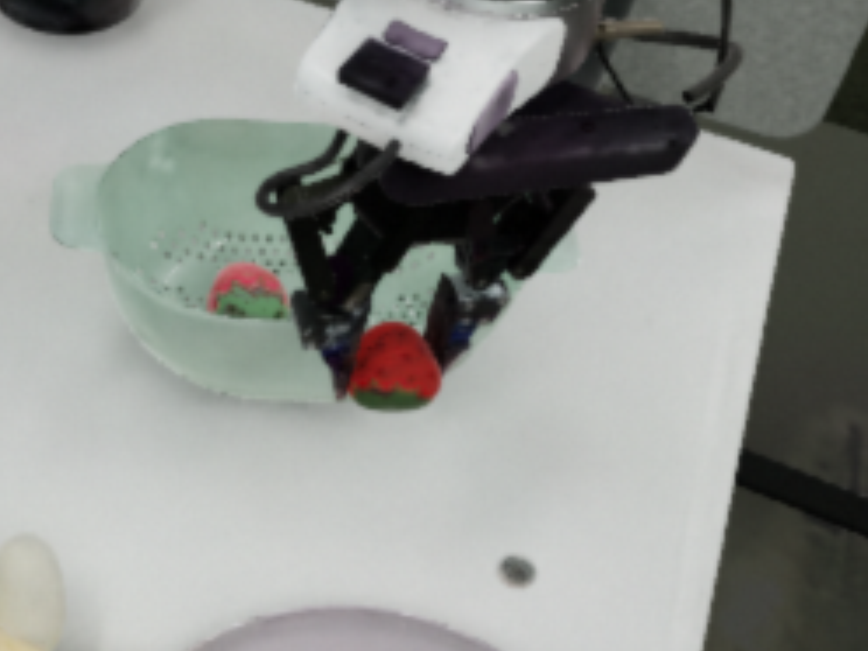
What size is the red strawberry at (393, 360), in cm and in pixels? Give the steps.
True size ≈ 4.2 cm
Edge pixels: (393, 322), (393, 413)
Apparent size = 413 - 322 = 91 px
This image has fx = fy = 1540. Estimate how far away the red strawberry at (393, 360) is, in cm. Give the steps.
Distance = focal length × true size / apparent size = 1540 × 4.2 / 91 = 71.1 cm
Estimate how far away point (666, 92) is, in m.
1.19
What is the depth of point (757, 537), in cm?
163.1
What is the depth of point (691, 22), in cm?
114.8
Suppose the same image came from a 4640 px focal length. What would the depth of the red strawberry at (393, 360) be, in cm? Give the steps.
Distance = focal length × true size / apparent size = 4640 × 4.2 / 91 = 214.2 cm
